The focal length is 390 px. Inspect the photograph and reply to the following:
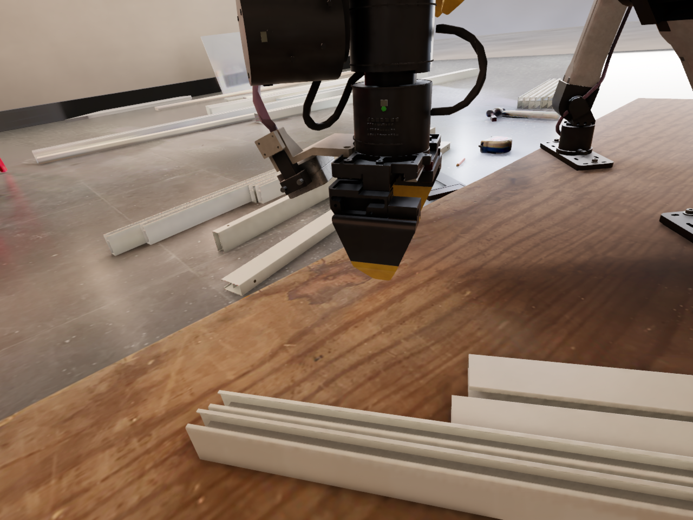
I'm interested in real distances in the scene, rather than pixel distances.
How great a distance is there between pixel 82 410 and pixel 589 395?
45.4 cm

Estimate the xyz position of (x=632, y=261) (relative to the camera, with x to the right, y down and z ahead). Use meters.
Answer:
(0.362, 0.002, 0.497)

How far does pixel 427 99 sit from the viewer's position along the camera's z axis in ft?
0.887

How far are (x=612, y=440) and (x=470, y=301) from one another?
20.5 centimetres

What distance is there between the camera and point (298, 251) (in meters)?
0.649

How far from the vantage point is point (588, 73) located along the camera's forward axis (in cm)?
76.4

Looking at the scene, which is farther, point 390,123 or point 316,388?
point 316,388

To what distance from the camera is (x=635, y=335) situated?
38.7 cm

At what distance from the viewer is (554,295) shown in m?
0.455

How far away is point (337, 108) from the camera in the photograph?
0.989ft

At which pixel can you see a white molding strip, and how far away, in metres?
[262,269], 0.590 metres

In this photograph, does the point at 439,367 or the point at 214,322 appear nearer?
the point at 439,367

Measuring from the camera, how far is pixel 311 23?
22.6 centimetres

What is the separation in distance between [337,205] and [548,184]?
623mm

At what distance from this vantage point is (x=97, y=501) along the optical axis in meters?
0.298

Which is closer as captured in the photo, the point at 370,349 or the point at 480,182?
the point at 370,349

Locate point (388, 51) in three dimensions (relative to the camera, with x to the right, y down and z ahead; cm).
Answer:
(2.6, -13.1, 24.7)

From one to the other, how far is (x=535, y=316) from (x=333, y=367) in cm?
22.6
